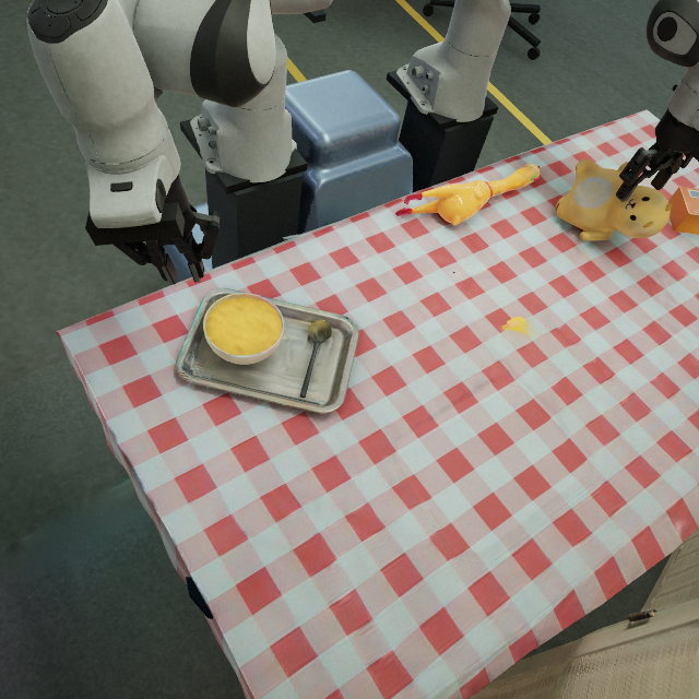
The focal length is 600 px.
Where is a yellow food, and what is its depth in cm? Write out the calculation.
Pixel: (233, 332)
Edge pixels: (206, 326), (281, 326)
Apparent size = 281 - 206 = 75 px
Real size: about 10.8 cm
Distance = focal length * real size / apparent size = 600 * 10.8 / 75 = 86.4 cm
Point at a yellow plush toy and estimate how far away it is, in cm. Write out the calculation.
Pixel: (648, 216)
Edge pixels: (559, 199), (667, 199)
Apparent size = 667 - 559 = 108 px
Real size: about 19.1 cm
Distance = focal length * real size / apparent size = 600 * 19.1 / 108 = 106.1 cm
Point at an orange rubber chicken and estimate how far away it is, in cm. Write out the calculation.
Pixel: (461, 208)
Edge pixels: (465, 183), (473, 215)
Apparent size = sqrt((473 - 465)^2 + (215 - 183)^2) = 33 px
Real size: about 5.9 cm
Distance = focal length * real size / apparent size = 600 * 5.9 / 33 = 107.3 cm
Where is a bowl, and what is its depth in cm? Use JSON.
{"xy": [245, 358], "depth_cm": 84.3}
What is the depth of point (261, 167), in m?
1.092
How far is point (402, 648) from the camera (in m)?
0.708
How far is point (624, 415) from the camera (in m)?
0.942
